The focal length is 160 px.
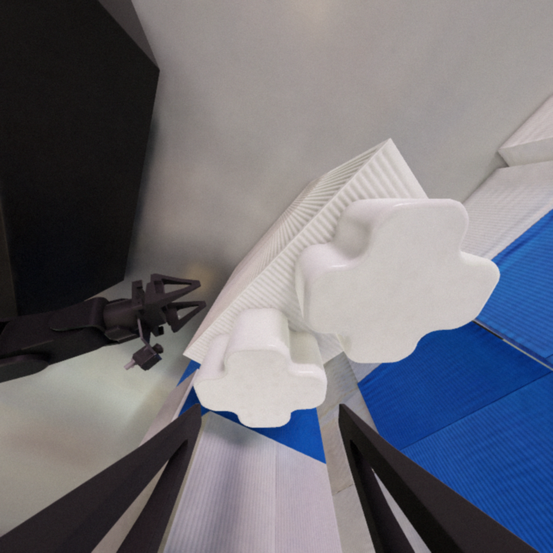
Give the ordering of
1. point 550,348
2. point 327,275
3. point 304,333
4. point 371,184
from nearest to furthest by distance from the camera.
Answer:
point 327,275
point 371,184
point 304,333
point 550,348

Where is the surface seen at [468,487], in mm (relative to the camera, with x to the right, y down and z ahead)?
(285, 314, 241)

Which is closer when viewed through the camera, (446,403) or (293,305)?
(293,305)

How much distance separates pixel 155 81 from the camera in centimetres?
29.3

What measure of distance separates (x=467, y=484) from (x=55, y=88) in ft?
2.51

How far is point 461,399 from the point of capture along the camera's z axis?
285 millimetres

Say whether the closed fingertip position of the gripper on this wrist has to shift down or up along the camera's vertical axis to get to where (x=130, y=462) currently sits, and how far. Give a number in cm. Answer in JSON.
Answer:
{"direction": "up", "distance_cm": 1.8}

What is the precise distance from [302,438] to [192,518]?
0.25 m

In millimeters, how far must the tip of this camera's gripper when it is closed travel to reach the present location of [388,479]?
60

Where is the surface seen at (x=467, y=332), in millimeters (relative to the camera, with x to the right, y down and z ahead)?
(373, 109, 316)

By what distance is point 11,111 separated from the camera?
0.564 feet

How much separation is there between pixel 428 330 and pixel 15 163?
46.2 cm

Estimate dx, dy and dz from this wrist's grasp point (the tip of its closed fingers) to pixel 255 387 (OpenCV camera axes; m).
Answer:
(-0.016, 0.025, 0.059)

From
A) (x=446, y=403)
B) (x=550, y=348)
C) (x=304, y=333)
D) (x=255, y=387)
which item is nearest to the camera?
(x=255, y=387)

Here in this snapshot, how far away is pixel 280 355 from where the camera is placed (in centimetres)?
13.7

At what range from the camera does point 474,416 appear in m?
0.27

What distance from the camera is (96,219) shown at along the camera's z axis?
31.2 centimetres

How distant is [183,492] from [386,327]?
0.29 metres

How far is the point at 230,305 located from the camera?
177 mm

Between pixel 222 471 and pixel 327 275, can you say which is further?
pixel 222 471

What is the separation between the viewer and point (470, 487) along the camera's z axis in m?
0.24

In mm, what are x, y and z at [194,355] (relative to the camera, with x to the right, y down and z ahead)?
(-107, 103, 211)

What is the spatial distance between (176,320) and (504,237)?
2.176 feet

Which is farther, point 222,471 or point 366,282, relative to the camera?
point 222,471

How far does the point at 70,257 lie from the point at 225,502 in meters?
0.46

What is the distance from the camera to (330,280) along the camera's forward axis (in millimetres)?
107

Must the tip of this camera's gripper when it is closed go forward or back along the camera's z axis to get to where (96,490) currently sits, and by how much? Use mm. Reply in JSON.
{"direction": "back", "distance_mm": 50}
